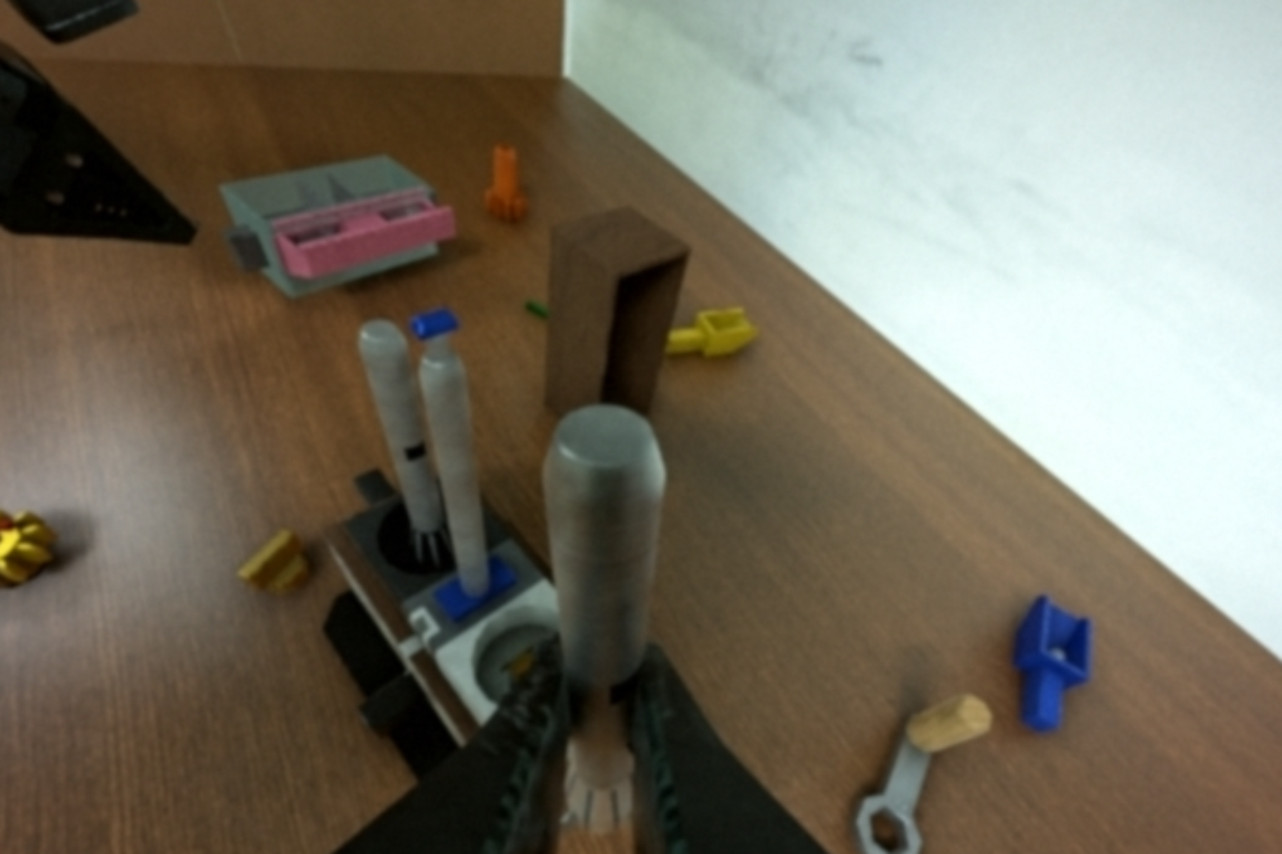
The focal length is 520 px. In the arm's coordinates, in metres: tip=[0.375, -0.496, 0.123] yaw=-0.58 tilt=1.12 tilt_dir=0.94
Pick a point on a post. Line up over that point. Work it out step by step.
Post: pixel (457, 462)
Going straight down, the gripper lands at: (559, 801)
Gap right in the image ≈ -0.040 m
Gap up in the image ≈ 0.057 m
Image right, in the arm's axes = (cos(yaw), sin(yaw)) = (cos(-0.58), sin(-0.58)) = (0.836, -0.548)
Image up, in the arm's axes = (-sin(yaw), cos(yaw)) = (0.548, 0.836)
Move = gap right * image right + gap up * image up = -0.040 * (0.836, -0.548) + 0.057 * (0.548, 0.836) = (-0.002, 0.070) m
Goal = tip + move = (0.375, -0.496) + (-0.002, 0.070) = (0.373, -0.426) m
Length of the move = sqrt((-0.002)^2 + 0.070^2) = 0.070 m
Lined up already (within 0.02 m)? 0.070 >= 0.02, so no
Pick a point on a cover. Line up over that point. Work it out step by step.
Cover: pixel (605, 323)
Going straight down, the gripper lands at: (559, 801)
Gap right in the image ≈ -0.002 m
Gap up in the image ≈ 0.209 m
Image right, in the arm's axes = (cos(yaw), sin(yaw)) = (cos(-0.58), sin(-0.58)) = (0.836, -0.548)
Image up, in the arm's axes = (-sin(yaw), cos(yaw)) = (0.548, 0.836)
Move = gap right * image right + gap up * image up = -0.002 * (0.836, -0.548) + 0.209 * (0.548, 0.836) = (0.113, 0.176) m
Goal = tip + move = (0.375, -0.496) + (0.113, 0.176) = (0.488, -0.320) m
Length of the move = sqrt(0.113^2 + 0.176^2) = 0.209 m
Lined up already (within 0.02 m)? 0.209 >= 0.02, so no
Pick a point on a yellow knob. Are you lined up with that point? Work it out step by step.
Yellow knob: pixel (274, 577)
Going straight down, the gripper lands at: (559, 801)
Gap right in the image ≈ -0.144 m
Gap up in the image ≈ 0.087 m
Image right, in the arm's axes = (cos(yaw), sin(yaw)) = (cos(-0.58), sin(-0.58)) = (0.836, -0.548)
Image up, in the arm's axes = (-sin(yaw), cos(yaw)) = (0.548, 0.836)
Move = gap right * image right + gap up * image up = -0.144 * (0.836, -0.548) + 0.087 * (0.548, 0.836) = (-0.073, 0.152) m
Goal = tip + move = (0.375, -0.496) + (-0.073, 0.152) = (0.302, -0.344) m
Length of the move = sqrt((-0.073)^2 + 0.152^2) = 0.169 m
Lined up (within 0.02 m)? 0.169 >= 0.02, so no
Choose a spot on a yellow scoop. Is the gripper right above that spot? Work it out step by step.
Yellow scoop: pixel (727, 326)
Going straight down, the gripper lands at: (559, 801)
Gap right in the image ≈ 0.108 m
Gap up in the image ≈ 0.361 m
Image right, in the arm's axes = (cos(yaw), sin(yaw)) = (cos(-0.58), sin(-0.58)) = (0.836, -0.548)
Image up, in the arm's axes = (-sin(yaw), cos(yaw)) = (0.548, 0.836)
Move = gap right * image right + gap up * image up = 0.108 * (0.836, -0.548) + 0.361 * (0.548, 0.836) = (0.288, 0.243) m
Goal = tip + move = (0.375, -0.496) + (0.288, 0.243) = (0.663, -0.253) m
Length of the move = sqrt(0.288^2 + 0.243^2) = 0.377 m
Lined up (within 0.02 m)? 0.377 >= 0.02, so no
